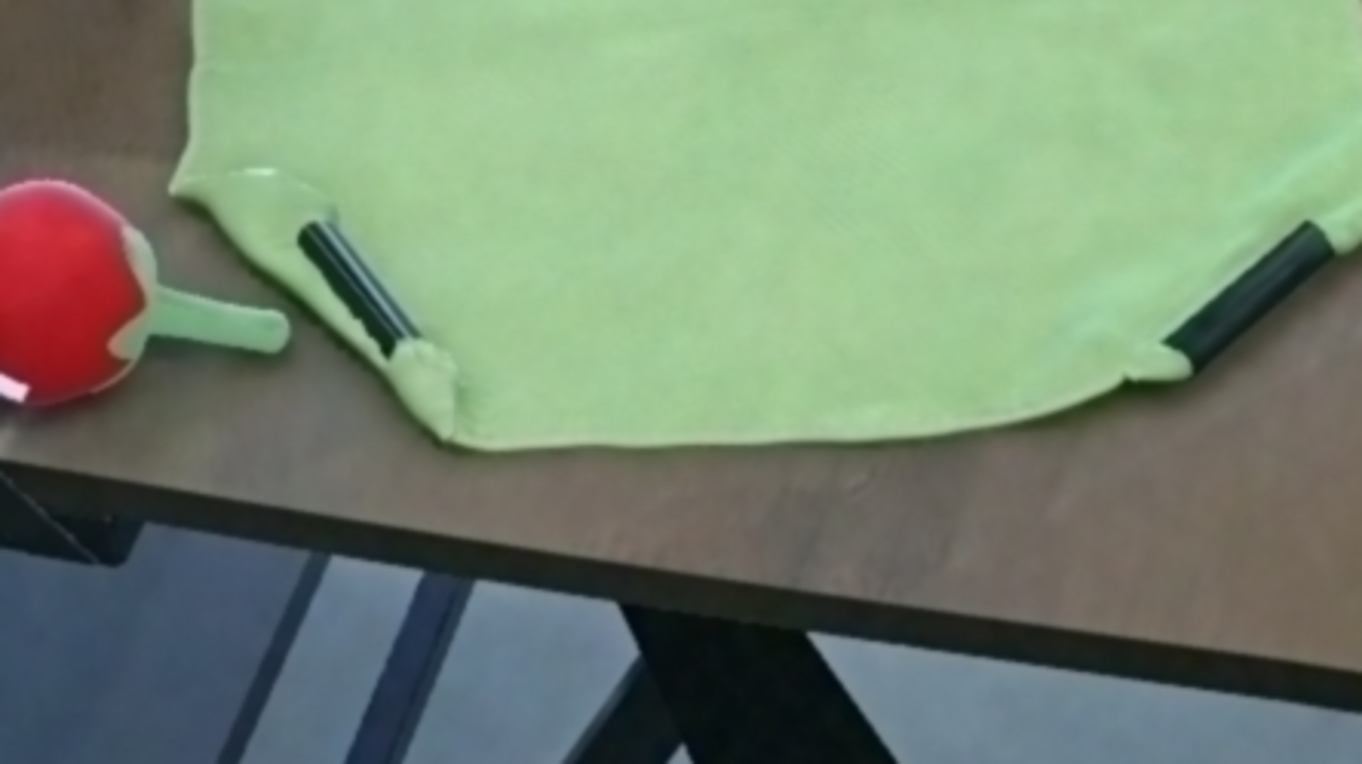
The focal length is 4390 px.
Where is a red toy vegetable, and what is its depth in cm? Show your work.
Location: (53, 271)
Endpoints: (83, 190), (125, 373)
Span in the image = √((125 - 83)² + (373 - 190)²) = 188 px
Actual span ≈ 4.5 cm
Distance = focal length × actual span / span in the image = 4390 × 4.5 / 188 = 105.1 cm
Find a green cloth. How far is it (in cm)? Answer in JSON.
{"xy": [664, 84], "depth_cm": 110.5}
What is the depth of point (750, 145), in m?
1.084
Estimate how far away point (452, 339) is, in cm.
105.0
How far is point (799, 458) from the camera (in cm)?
100.7
